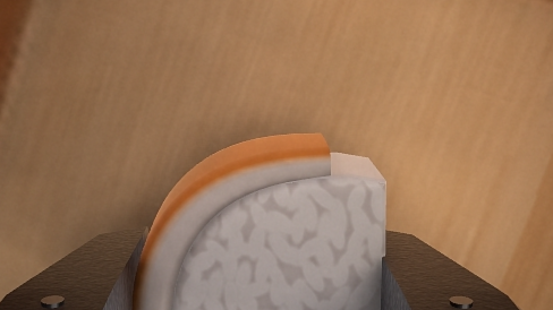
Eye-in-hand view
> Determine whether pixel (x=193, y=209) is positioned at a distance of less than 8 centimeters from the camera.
no
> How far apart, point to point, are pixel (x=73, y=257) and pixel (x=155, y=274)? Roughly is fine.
1 centimeter
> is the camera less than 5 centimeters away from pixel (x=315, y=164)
no
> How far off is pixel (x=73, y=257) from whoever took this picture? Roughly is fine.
11 centimeters
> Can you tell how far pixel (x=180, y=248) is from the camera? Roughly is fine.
11 centimeters
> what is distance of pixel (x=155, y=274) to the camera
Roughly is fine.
11 centimeters
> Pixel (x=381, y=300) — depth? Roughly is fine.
11 centimeters
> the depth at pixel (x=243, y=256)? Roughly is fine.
11 centimeters
